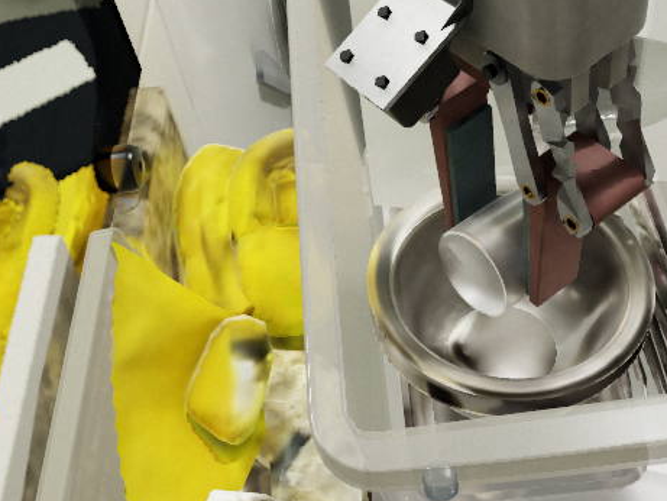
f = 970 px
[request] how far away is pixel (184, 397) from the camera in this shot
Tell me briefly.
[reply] Close to 42.6 centimetres.
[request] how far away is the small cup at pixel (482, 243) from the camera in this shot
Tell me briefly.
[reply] Close to 34.9 centimetres.
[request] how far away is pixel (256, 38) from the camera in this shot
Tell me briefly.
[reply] Close to 98.9 centimetres.
